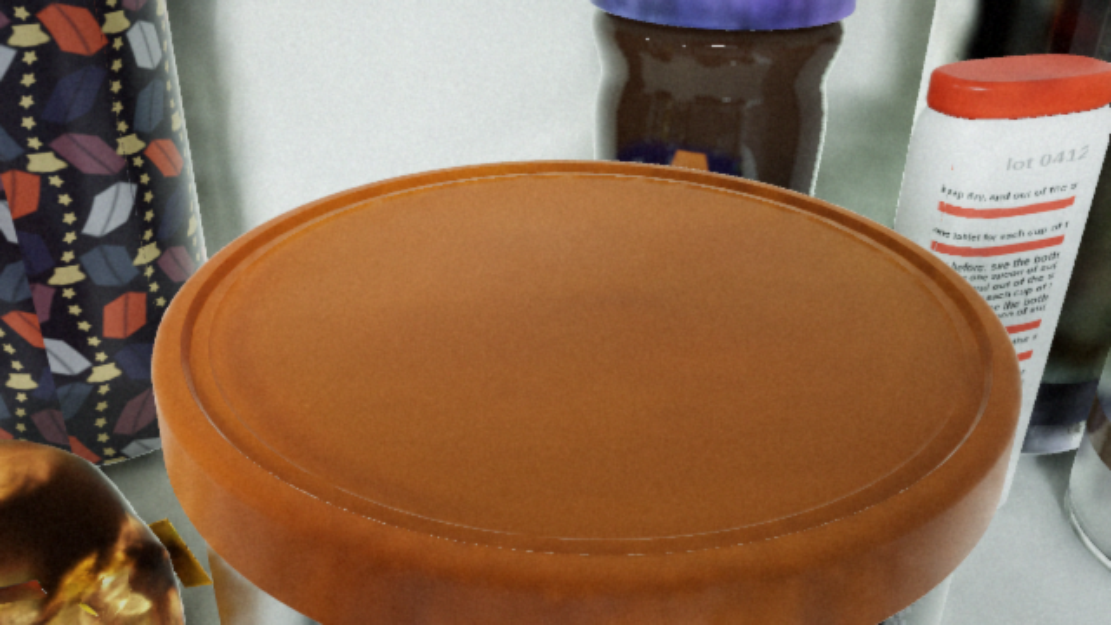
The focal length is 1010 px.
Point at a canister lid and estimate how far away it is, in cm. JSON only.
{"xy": [618, 322], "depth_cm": 9.0}
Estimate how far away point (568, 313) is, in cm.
9.1
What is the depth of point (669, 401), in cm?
7.9
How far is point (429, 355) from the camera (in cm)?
8.5
